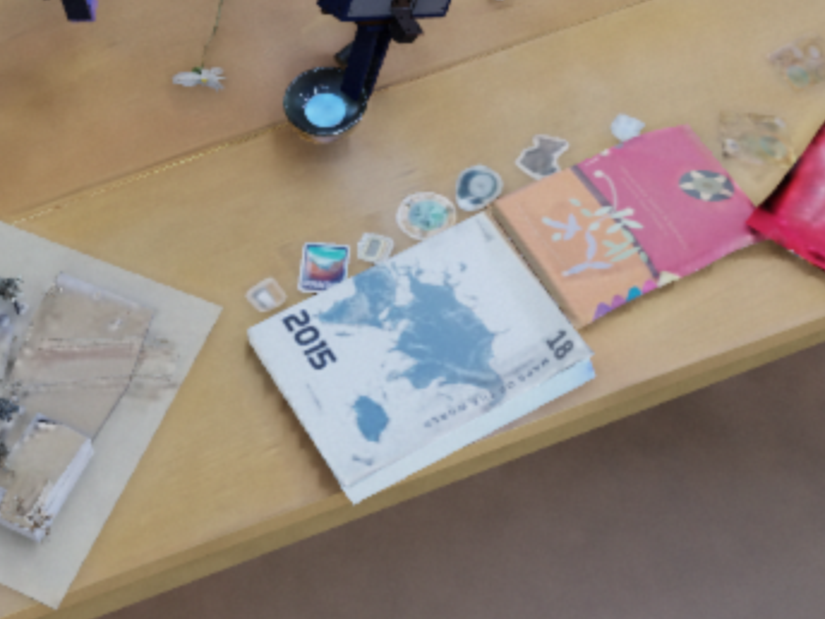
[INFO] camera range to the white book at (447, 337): 1.56 m
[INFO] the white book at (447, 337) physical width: 0.28 m
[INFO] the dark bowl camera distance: 1.72 m
